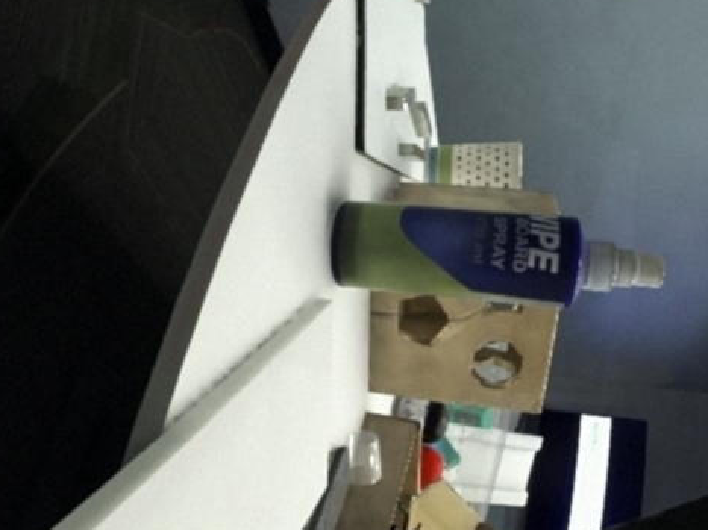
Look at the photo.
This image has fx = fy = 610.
[request] Hey, which is nearer the camera, the small whiteboard at column 404, row 58 or the whiteboard spray bottle at column 381, row 259?
[reply] The whiteboard spray bottle.
[request] i need the depth for the dark gray remote control at column 329, row 500
Give it in cm.
[reply] 36.3cm.
[request] Can you tell how far the spot at column 62, row 432 is from the camera? Give it in cm.
[reply] 117.7cm.
